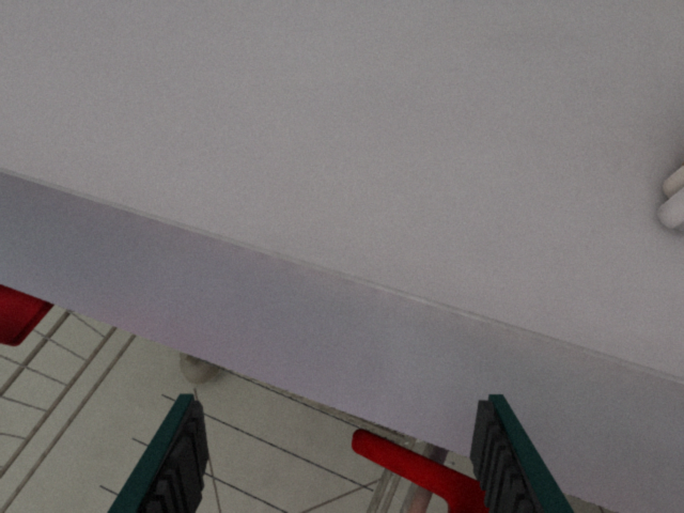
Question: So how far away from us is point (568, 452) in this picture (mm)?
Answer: roughly 291 millimeters

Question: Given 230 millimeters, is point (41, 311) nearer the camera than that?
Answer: nope

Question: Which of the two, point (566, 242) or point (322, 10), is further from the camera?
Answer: point (322, 10)

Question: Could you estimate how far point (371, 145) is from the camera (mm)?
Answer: roughly 398 millimeters

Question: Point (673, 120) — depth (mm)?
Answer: roughly 408 millimeters

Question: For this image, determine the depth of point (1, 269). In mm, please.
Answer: roughly 358 millimeters

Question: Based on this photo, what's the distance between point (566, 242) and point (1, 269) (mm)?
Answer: roughly 491 millimeters

